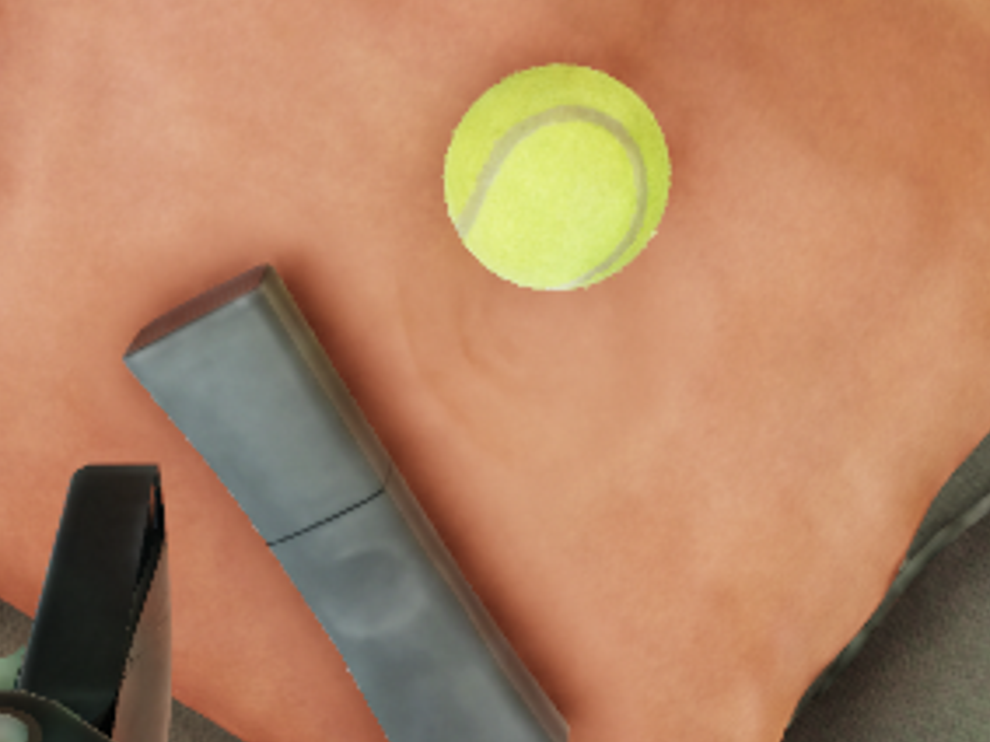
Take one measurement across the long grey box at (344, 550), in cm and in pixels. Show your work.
Actual size ≈ 4.7 cm
Opposite edges: (294, 583), (419, 503)
Size in the image = √((419 - 294)² + (583 - 503)²) = 148 px
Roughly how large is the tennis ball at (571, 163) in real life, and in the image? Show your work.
Actual size ≈ 6.3 cm
Opposite edges: (477, 258), (637, 98)
Size in the image = √((637 - 477)² + (258 - 98)²) = 226 px
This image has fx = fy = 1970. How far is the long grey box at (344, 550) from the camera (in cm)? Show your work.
Depth = focal length × actual size / size in the image = 1970 × 4.7 / 148 = 62.6 cm
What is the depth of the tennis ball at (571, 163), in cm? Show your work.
Depth = focal length × actual size / size in the image = 1970 × 6.3 / 226 = 54.9 cm
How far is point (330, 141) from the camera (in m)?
0.586
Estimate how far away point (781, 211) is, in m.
0.620
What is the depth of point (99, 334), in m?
0.614
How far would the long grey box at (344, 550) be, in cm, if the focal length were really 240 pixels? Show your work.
Depth = focal length × actual size / size in the image = 240 × 4.7 / 148 = 7.6 cm
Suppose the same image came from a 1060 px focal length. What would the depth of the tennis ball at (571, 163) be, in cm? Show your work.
Depth = focal length × actual size / size in the image = 1060 × 6.3 / 226 = 29.5 cm
